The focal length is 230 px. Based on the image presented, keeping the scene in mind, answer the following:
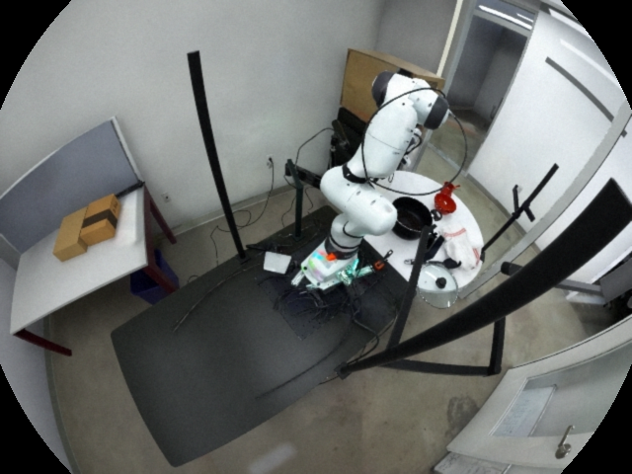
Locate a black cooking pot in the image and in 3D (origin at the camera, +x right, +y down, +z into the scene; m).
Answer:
(407, 202), at (0.524, -0.196, 1.268)

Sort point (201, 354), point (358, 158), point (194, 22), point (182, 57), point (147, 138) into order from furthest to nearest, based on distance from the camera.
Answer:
point (147, 138) > point (182, 57) > point (194, 22) > point (201, 354) > point (358, 158)

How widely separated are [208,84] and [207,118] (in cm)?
110.9

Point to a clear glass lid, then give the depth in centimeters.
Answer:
(441,284), 98.3 centimeters

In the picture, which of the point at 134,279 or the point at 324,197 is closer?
the point at 134,279

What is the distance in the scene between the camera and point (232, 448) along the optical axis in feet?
3.329

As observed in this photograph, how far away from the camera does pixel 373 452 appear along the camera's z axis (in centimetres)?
106.1

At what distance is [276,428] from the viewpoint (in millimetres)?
1148

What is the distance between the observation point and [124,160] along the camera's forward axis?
44.63 inches

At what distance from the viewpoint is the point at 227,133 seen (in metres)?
1.530

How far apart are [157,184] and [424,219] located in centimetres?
187.3

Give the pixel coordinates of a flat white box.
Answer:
(282, 261)

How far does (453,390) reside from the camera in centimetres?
131.2

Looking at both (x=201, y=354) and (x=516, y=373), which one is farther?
(x=516, y=373)

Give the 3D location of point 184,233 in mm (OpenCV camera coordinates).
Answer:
(-1233, -32, 1958)

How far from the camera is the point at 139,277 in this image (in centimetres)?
137.8

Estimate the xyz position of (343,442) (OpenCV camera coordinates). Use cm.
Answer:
(17.7, 134.4, 110.9)

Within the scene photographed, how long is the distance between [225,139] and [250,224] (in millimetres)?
803

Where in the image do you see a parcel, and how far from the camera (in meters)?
[75, 220], 0.961 meters

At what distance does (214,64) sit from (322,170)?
4.998 feet

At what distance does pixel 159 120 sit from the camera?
115.5 centimetres

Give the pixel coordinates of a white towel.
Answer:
(458,252)
